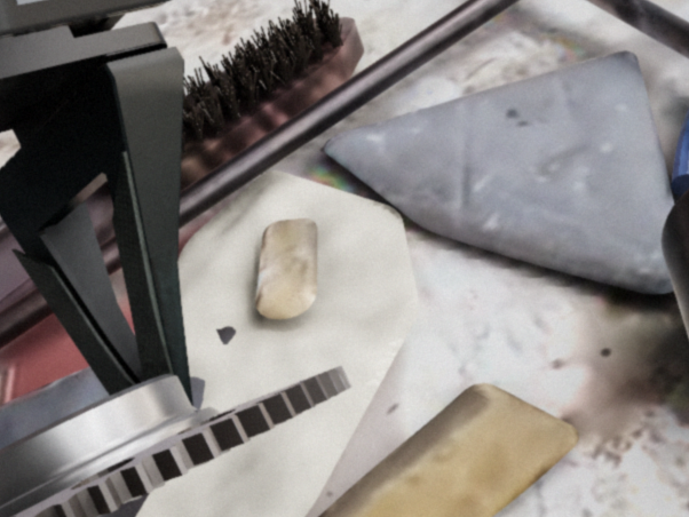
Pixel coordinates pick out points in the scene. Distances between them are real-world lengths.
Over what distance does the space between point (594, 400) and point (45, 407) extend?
0.16 m

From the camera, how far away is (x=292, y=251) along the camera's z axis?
1.295 feet

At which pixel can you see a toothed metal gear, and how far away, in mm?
[71,462], 251 mm

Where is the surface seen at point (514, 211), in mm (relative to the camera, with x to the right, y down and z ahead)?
(49, -14, 387)

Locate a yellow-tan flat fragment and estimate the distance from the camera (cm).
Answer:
(521, 447), 33.1 cm

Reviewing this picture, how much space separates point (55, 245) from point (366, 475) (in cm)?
9.7

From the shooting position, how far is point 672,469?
32.1cm

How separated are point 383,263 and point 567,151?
0.07 meters

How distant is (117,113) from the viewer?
0.931 ft

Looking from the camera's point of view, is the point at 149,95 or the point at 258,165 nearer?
the point at 149,95

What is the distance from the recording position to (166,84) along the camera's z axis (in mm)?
292

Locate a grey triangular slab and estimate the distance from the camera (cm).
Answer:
[503,183], 39.6 cm

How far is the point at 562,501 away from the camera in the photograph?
0.32 meters

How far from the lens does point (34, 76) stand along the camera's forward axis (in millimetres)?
273

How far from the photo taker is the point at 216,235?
0.42 metres

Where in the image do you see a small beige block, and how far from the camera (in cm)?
(276, 300), 38.1 cm

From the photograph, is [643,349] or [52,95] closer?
[52,95]

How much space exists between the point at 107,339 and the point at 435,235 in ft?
0.41

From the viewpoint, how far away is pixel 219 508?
34.7 cm

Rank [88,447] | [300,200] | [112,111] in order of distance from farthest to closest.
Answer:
[300,200]
[112,111]
[88,447]

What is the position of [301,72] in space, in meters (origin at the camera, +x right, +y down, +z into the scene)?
(-0.015, -0.063, 0.449)
